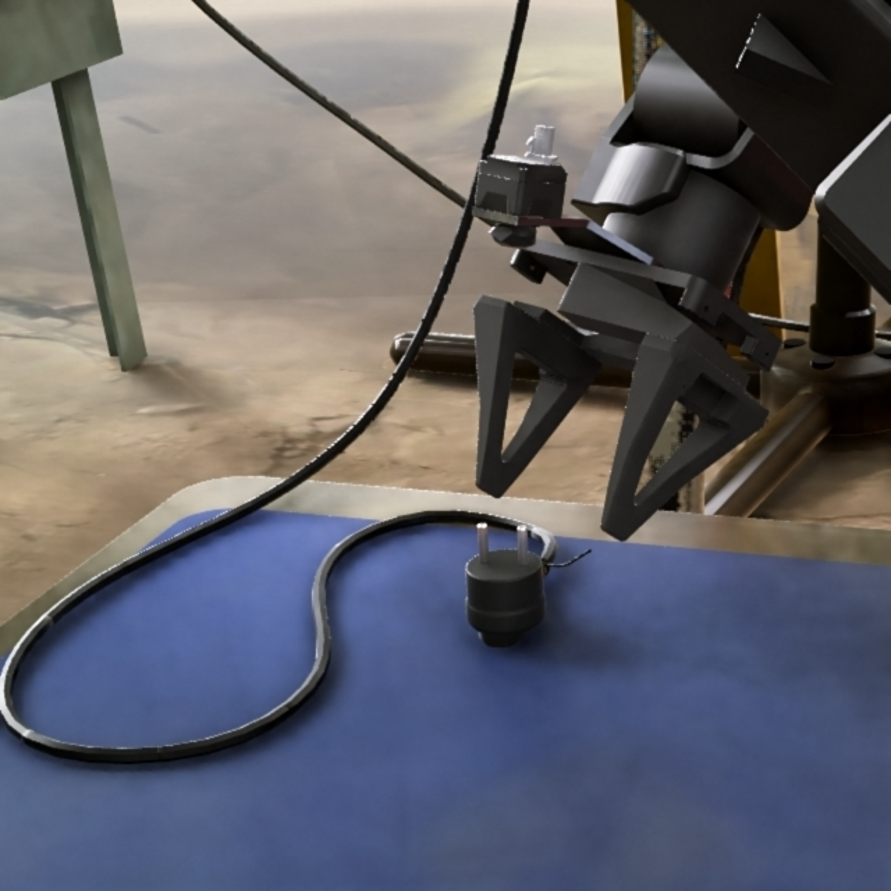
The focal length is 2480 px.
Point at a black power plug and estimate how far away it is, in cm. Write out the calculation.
Location: (494, 585)
Edge pixels: (466, 585), (544, 585)
Span in the image = 544 - 466 = 78 px
Real span ≈ 3.1 cm
Distance from the camera = focal length × real span / span in the image = 2480 × 3.1 / 78 = 98.6 cm
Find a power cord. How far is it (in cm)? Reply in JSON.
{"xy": [322, 579], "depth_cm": 104.7}
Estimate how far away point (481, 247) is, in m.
2.190
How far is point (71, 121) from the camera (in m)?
1.816
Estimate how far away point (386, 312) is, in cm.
201.4
